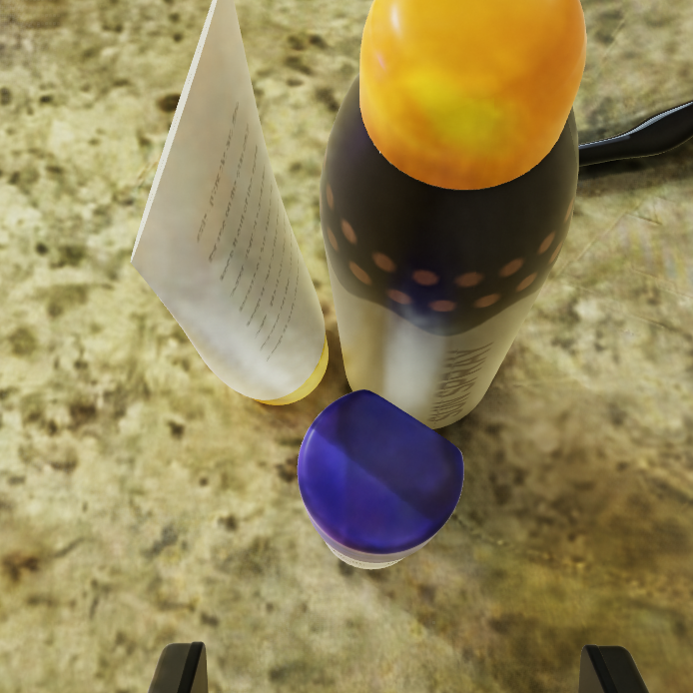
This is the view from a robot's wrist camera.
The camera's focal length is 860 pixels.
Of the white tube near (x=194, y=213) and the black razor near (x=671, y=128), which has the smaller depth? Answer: white tube
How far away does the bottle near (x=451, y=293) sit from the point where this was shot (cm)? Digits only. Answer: 16
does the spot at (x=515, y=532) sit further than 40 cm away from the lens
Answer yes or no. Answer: no
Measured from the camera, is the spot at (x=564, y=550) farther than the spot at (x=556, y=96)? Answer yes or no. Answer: yes
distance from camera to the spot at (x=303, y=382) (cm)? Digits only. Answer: 27
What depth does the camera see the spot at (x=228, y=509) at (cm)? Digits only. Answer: 29
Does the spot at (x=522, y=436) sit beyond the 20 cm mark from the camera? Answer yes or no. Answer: yes
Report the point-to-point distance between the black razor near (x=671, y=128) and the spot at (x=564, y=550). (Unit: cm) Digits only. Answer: 16
